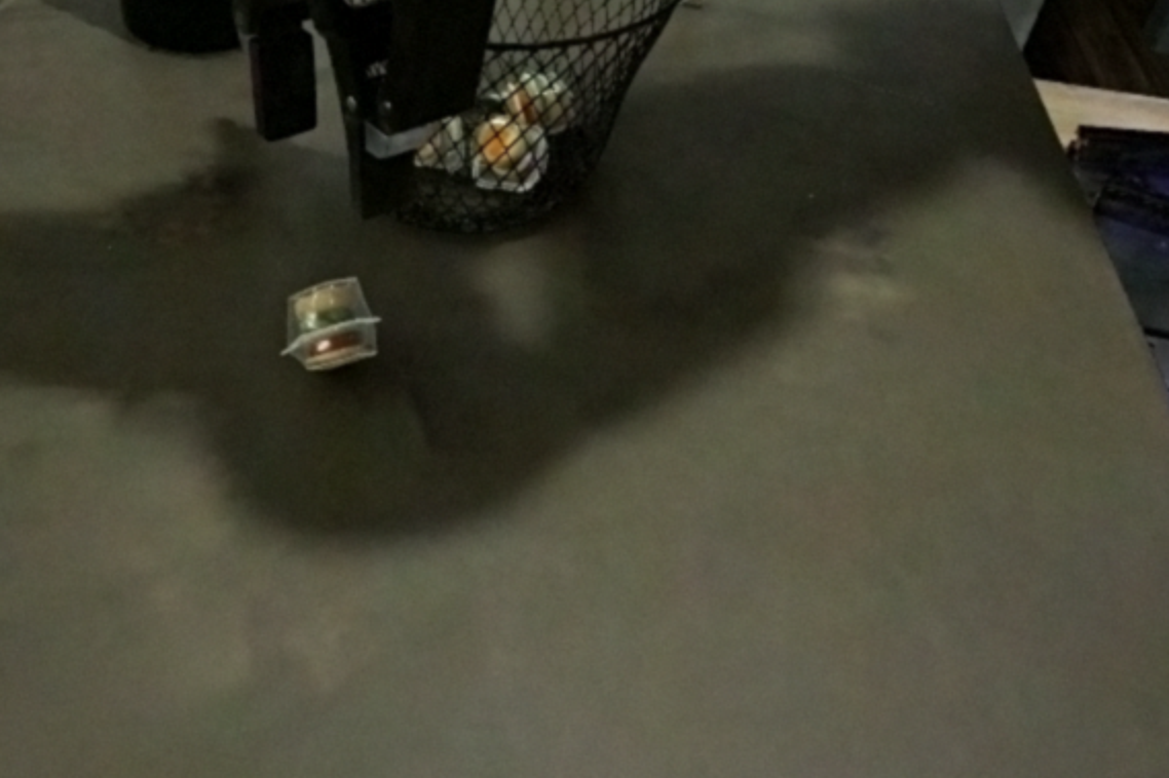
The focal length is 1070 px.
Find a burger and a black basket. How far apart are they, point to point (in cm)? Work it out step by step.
Burger: at (346, 333), depth ≈ 40.9 cm
Black basket: at (559, 198), depth ≈ 51.9 cm
Offset in the image plane ≈ 11.4 cm
Depth offset = 51.9 − 40.9 = 11.0 cm
Total distance = √(offset in the image plane² + depth offset²) = √(11.4² + 11.0²) = 15.8 cm
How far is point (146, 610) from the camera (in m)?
0.341
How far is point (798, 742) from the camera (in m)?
0.325
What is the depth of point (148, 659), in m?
0.328
